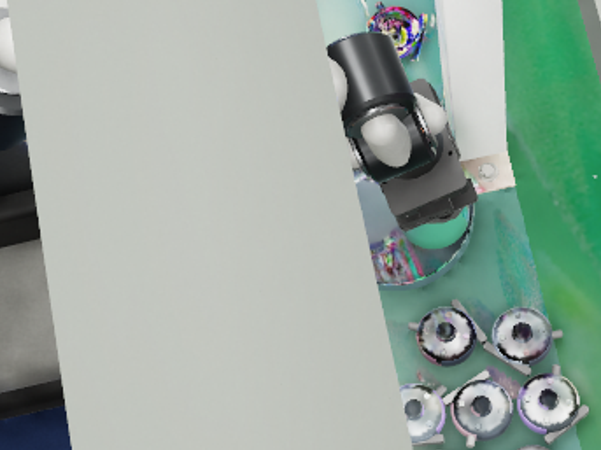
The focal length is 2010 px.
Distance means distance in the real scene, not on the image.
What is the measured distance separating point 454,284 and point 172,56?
39.16 inches

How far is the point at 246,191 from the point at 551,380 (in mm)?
975

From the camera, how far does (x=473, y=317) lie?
5.691 feet

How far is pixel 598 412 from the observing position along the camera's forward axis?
1.693m

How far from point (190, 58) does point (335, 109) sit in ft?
0.202

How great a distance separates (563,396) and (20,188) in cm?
86.7

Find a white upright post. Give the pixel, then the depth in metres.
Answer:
(465, 81), 1.638 metres

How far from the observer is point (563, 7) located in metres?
1.835

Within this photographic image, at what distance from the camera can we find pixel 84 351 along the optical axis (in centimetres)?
73.7

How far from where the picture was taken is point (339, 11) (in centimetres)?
185.8

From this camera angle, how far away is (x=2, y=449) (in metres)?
2.529

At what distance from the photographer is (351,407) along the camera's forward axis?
71.8 centimetres

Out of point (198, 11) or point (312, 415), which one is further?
point (198, 11)

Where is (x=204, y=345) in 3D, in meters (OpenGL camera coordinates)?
(-0.035, -0.044, -0.732)

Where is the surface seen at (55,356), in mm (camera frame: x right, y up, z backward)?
(-289, -155, -2363)

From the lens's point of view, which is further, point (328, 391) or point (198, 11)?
point (198, 11)

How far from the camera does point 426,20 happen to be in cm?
183.8
